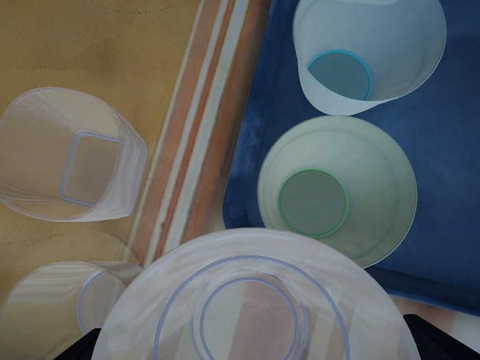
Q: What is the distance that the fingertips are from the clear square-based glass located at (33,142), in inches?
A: approx 7.3 in
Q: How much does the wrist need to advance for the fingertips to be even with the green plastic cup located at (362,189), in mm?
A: Approximately 143 mm.
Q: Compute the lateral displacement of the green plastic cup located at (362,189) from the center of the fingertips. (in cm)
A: Just about 7.0 cm right.
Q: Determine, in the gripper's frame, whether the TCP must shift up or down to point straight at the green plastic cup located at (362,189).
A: Move down.
